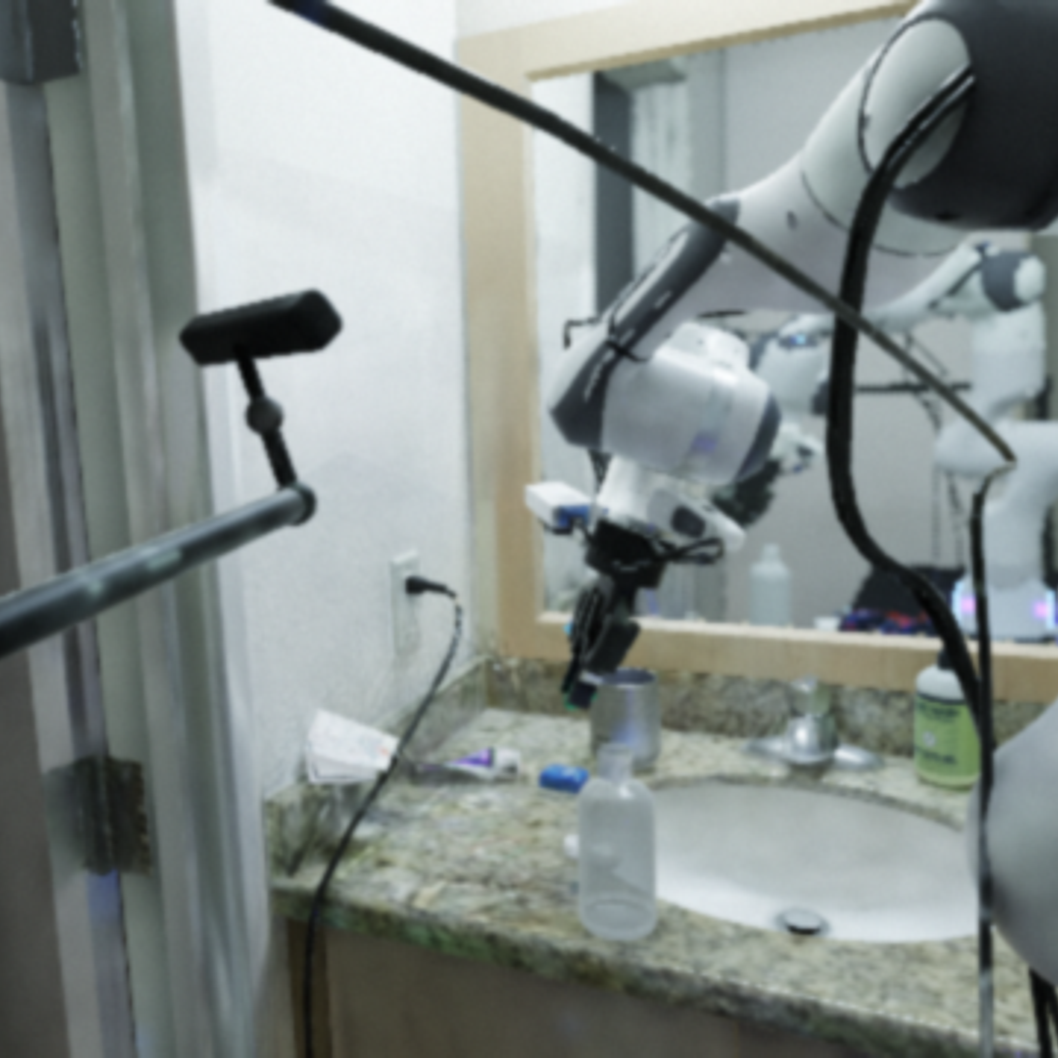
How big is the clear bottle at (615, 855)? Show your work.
Real size ≈ 13.5 cm
Edges: (614, 781), (618, 939)
Size in the image = sqrt((618 - 614)^2 + (939 - 781)^2) = 158 px
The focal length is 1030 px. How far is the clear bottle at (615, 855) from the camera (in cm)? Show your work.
Depth = focal length * real size / size in the image = 1030 * 13.5 / 158 = 88.0 cm
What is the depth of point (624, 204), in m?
1.309
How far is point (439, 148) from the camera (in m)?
1.342
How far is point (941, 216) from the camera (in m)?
0.467
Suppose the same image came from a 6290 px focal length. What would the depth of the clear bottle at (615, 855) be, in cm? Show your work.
Depth = focal length * real size / size in the image = 6290 * 13.5 / 158 = 537.4 cm
